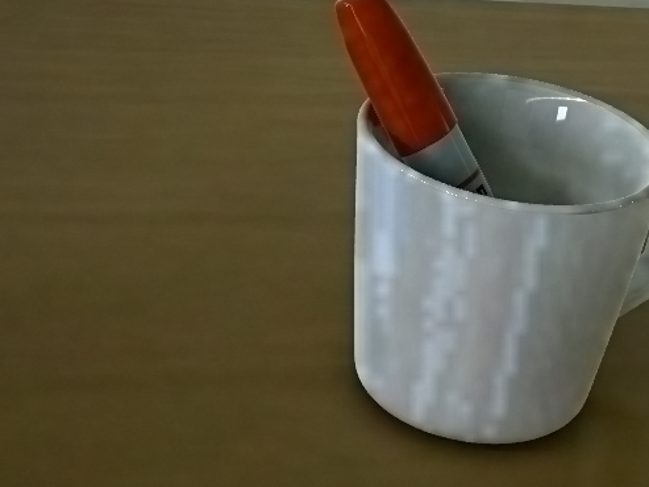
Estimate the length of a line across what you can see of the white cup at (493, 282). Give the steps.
Real span ≈ 12.0 cm
Endpoints: (450, 438), (550, 84)
Span in the image = √((550 − 450)² + (438 − 84)²) = 368 px
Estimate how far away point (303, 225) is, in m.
0.688
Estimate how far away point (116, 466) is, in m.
0.536
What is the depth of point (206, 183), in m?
0.705
